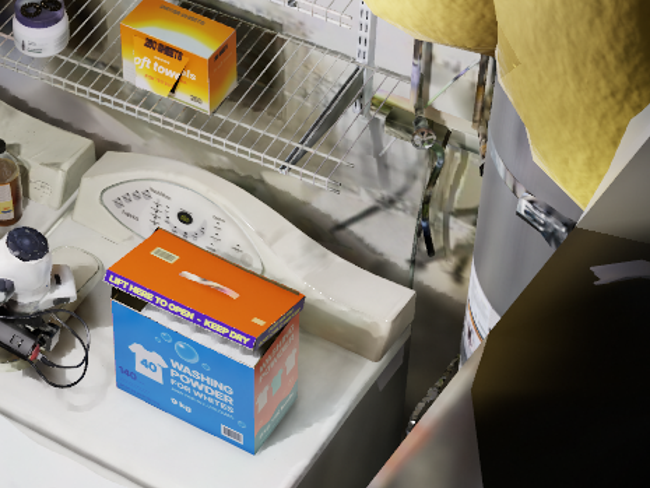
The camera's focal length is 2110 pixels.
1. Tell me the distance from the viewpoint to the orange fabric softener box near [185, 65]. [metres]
About 3.68 metres.
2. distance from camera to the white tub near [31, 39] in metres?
About 3.80 metres.
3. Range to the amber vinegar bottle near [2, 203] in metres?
About 3.92 metres.
